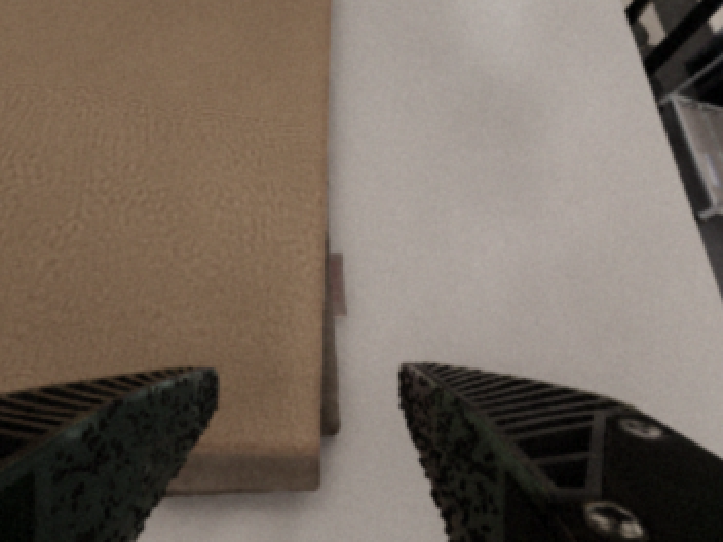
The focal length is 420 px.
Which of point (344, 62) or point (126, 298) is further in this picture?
point (344, 62)

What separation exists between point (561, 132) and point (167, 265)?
0.24 m

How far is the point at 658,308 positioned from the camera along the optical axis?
219 millimetres

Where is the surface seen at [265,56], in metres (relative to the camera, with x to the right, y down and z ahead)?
(-0.050, -0.110, 0.215)

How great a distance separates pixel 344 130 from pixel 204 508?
0.585 ft

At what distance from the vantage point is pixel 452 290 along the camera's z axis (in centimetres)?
19.6

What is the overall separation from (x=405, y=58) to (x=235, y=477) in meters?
0.24

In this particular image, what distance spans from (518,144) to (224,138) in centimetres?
16.4

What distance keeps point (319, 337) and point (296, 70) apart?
0.460ft

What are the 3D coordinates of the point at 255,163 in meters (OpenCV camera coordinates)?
(-0.047, -0.048, 0.185)

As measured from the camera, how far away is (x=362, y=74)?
0.800 ft

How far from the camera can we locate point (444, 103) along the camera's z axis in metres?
0.25

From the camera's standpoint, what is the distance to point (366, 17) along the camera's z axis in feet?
0.88

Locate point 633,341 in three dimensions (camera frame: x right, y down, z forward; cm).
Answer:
(12.8, 3.4, 20.7)

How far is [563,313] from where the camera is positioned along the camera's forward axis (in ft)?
0.67

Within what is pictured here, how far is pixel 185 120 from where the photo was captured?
186mm

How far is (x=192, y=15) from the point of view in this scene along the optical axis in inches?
8.45

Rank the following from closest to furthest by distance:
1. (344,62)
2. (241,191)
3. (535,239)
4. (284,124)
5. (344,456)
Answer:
1. (344,456)
2. (241,191)
3. (284,124)
4. (535,239)
5. (344,62)

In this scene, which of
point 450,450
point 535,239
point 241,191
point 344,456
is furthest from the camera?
point 535,239

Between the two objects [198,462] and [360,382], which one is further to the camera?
[360,382]

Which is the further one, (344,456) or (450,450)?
(344,456)

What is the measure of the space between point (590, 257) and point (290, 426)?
0.17 metres

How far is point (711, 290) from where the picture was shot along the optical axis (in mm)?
233
